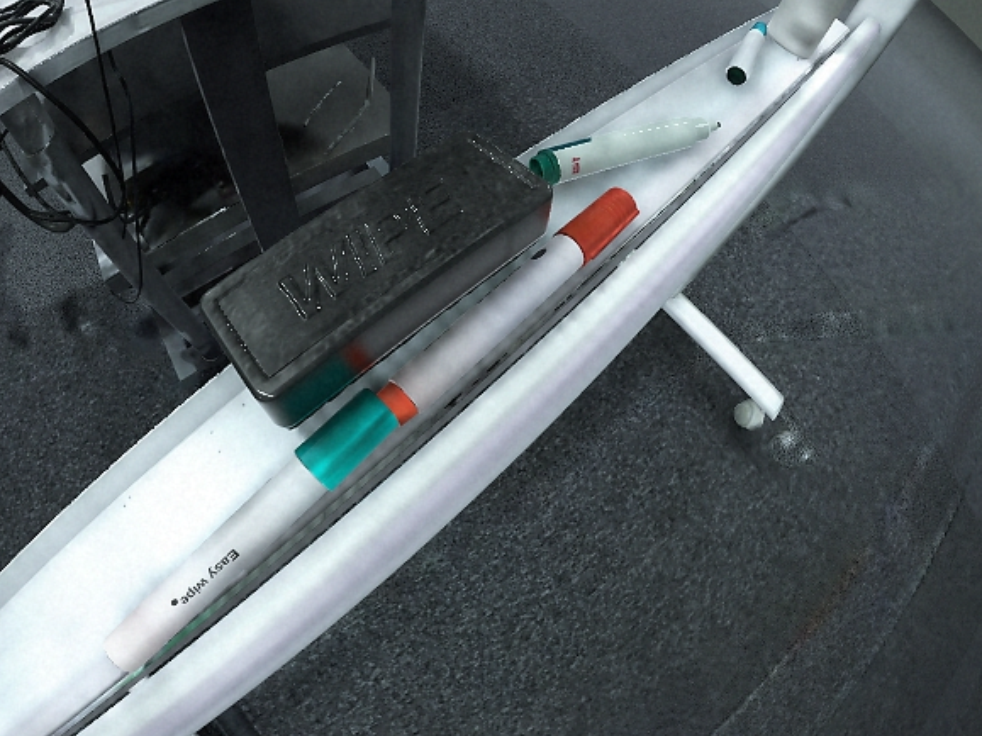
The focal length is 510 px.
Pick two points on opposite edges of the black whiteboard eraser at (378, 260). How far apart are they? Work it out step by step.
Real size ~ 5.4 cm
Opposite edges: (336, 203), (427, 325)
Size in the image = sqrt((427 - 336)**2 + (325 - 203)**2) = 152 px
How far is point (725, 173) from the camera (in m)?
0.22
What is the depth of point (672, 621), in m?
0.85
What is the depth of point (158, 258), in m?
0.70
